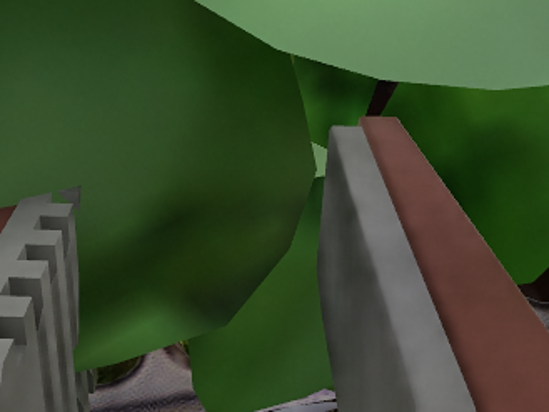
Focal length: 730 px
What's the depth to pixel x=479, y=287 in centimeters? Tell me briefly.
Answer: It's roughly 4.7 centimeters from the lens.
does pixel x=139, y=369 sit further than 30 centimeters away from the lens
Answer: no
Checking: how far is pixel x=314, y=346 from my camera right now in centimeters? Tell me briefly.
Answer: Roughly 7.1 centimeters from the viewpoint.
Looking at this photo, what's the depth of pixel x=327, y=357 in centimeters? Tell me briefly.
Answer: Roughly 7.0 centimeters.
